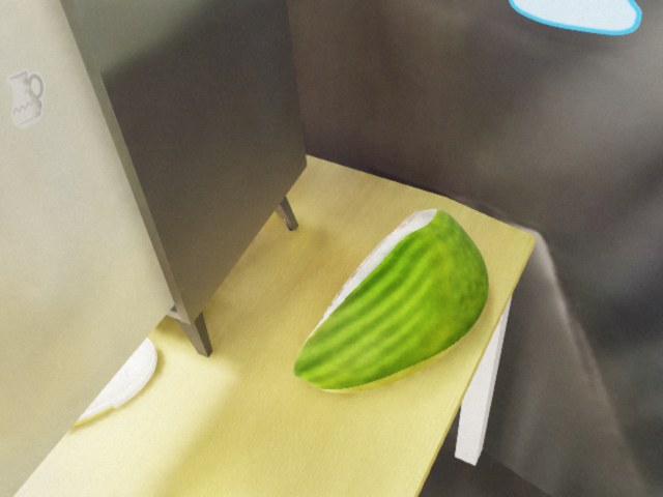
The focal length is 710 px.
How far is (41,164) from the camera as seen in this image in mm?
625

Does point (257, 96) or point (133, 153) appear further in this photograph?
point (257, 96)

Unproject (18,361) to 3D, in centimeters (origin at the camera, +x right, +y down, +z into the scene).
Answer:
(-29.9, 10.8, 67.7)

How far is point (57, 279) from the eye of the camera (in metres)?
0.69

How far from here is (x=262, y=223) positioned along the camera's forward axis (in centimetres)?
98.9

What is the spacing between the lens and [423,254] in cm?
91.8

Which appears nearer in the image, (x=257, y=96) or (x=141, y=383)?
(x=257, y=96)

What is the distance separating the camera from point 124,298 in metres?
0.79

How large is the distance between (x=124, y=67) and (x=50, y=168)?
0.11 meters

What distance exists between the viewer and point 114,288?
772 mm

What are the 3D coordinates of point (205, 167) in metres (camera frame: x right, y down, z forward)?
(-0.144, -0.093, 0.813)

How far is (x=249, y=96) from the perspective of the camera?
0.86 metres

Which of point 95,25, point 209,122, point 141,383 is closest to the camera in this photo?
point 95,25

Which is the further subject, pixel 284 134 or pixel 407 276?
pixel 284 134

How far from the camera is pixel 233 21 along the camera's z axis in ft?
2.56

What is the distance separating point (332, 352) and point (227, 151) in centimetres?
27.6

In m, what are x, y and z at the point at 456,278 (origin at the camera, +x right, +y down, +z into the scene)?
(0.164, 0.039, 0.929)

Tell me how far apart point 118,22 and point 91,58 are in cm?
4.2

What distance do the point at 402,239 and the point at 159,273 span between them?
31.5 centimetres

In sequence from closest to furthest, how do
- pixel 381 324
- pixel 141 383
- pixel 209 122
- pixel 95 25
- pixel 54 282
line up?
pixel 95 25, pixel 54 282, pixel 209 122, pixel 381 324, pixel 141 383

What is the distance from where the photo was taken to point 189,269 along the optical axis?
2.768 feet

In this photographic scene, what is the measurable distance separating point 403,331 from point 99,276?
0.36 metres

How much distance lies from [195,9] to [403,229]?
0.41 m
